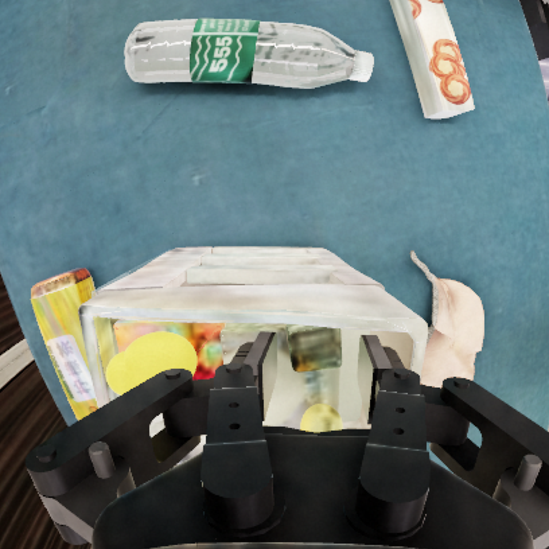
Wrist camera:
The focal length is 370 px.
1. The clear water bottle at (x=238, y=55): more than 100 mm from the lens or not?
yes
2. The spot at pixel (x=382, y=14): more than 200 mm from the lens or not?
yes
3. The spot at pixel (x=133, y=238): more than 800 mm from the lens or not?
no
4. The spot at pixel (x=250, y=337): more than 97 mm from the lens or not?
yes
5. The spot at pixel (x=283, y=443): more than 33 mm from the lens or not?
yes
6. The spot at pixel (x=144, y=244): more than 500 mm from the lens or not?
no
